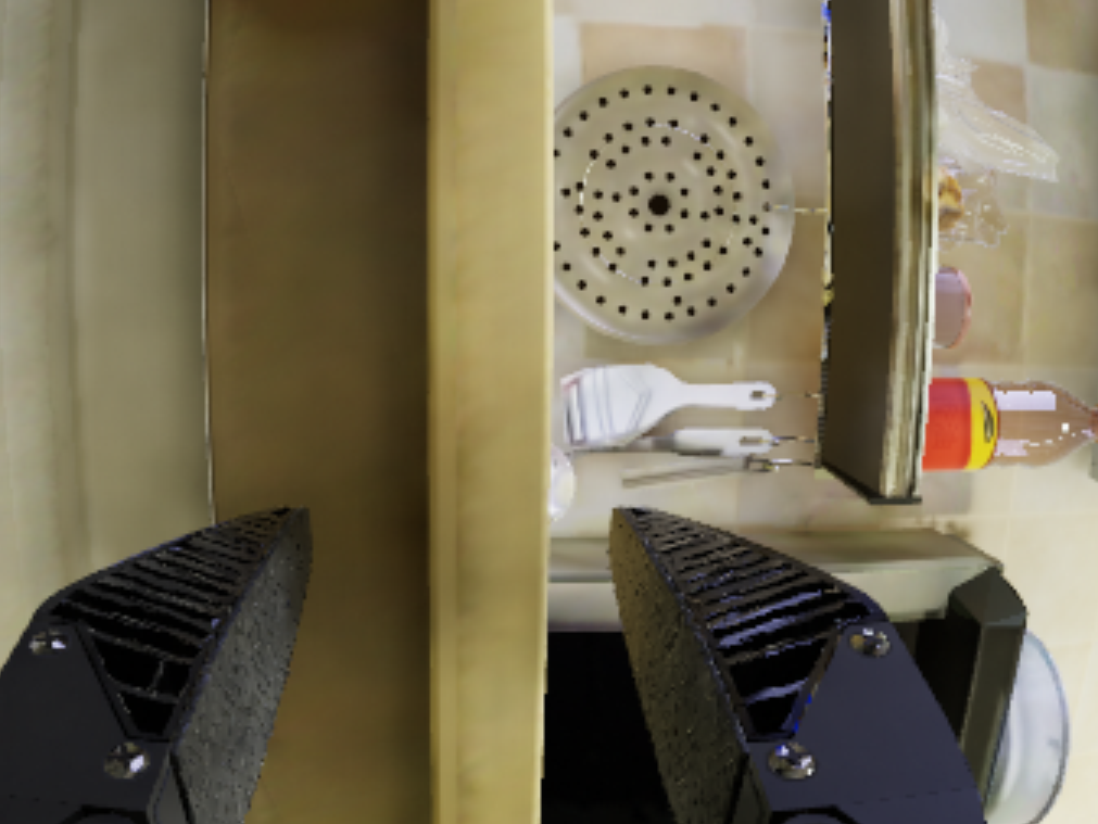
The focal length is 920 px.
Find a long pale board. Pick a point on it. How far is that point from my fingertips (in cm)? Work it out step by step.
Where the fingertips would meet: pixel (460, 520), depth ≈ 15.8 cm
Long pale board: pixel (496, 177), depth ≈ 11.7 cm
Forward = object depth − fingertip depth = 11.7 − 15.8 = -4.1 cm
Right of the fingertips ≈ 0.5 cm
Down from the fingertips ≈ -4.9 cm
Straight-line distance = √(forward² + right² + down²) = √((-4.1)² + 0.5² + (-4.9)²) = 6.4 cm
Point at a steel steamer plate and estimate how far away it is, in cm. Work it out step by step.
Position in the image: (685, 249)
Opposite edges: (674, 65), (674, 345)
Size in pixels = 345 − 65 = 280 px
Real size ≈ 23.4 cm
Depth = focal length × real size / size in pixels = 920 × 23.4 / 280 = 76.9 cm
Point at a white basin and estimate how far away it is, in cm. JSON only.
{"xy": [1031, 757], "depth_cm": 65.1}
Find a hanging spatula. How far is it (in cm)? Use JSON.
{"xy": [601, 398], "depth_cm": 76.3}
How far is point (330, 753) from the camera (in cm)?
20.0
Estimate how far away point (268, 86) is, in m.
0.177
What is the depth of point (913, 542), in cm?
77.3
